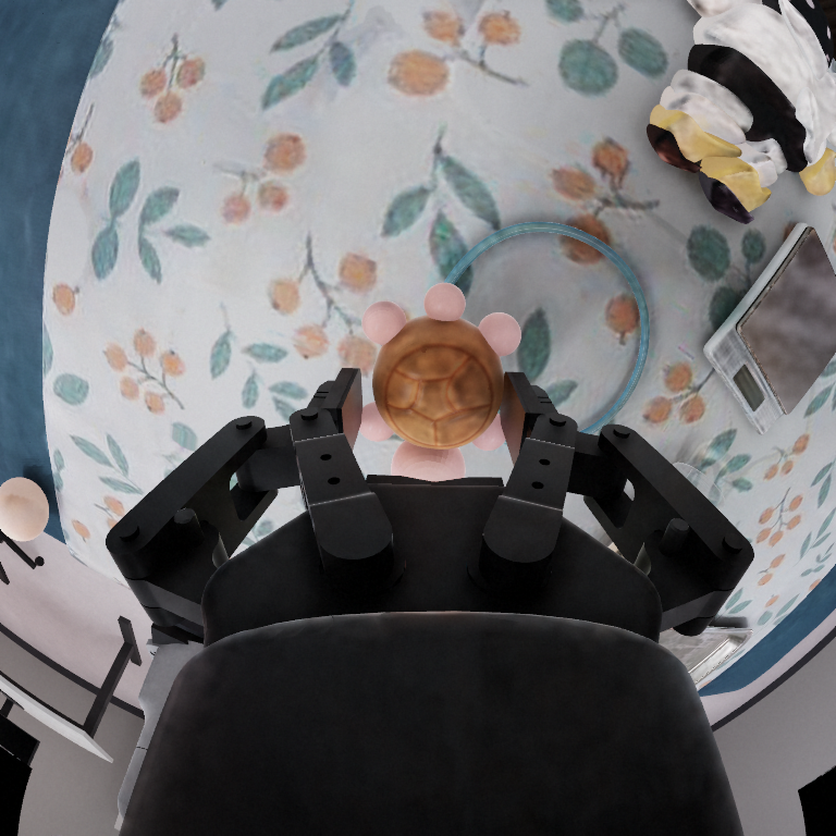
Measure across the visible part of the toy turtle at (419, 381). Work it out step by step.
Actual size ≈ 4.7 cm
Endpoints: (372, 380), (503, 383)
Apparent size = sqrt((503 - 372)^2 + (383 - 380)^2) = 131 px
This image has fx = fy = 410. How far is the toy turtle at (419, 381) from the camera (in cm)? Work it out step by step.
Depth = focal length * actual size / apparent size = 410 * 4.7 / 131 = 14.7 cm
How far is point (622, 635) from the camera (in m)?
0.032
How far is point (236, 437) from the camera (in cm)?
10.4
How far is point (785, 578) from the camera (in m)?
0.335
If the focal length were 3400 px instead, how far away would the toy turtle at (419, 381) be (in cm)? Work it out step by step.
Depth = focal length * actual size / apparent size = 3400 * 4.7 / 131 = 122.0 cm
